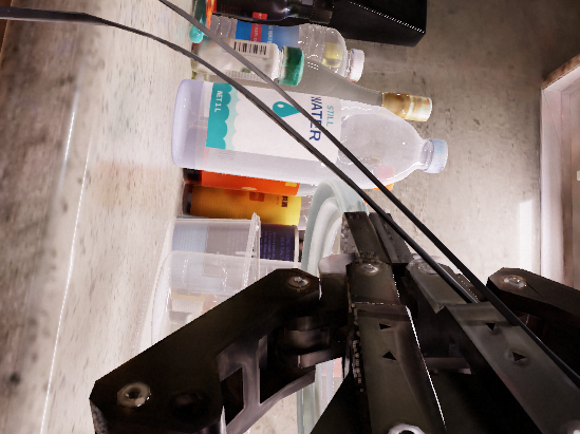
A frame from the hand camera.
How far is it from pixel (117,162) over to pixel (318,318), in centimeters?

about 15.0 centimeters

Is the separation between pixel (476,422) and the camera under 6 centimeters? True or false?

false

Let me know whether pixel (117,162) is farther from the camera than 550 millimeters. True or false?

false

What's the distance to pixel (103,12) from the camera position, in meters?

about 0.189 meters

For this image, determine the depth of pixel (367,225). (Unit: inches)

about 6.1 inches

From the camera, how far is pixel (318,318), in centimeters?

about 11.8 centimeters

